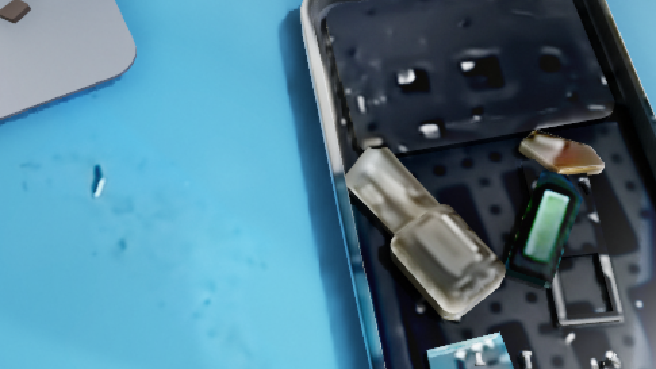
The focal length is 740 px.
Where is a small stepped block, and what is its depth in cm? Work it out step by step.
Position in the image: (424, 250)
Edge pixels: (391, 255), (446, 205)
Span in the image = √((446 − 391)² + (255 − 205)²) = 74 px
Real span ≈ 1.7 cm
Depth = focal length × real span ÷ span in the image = 740 × 1.7 ÷ 74 = 17.0 cm
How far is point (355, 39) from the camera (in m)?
0.183
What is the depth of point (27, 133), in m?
0.175
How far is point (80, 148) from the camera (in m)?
0.174
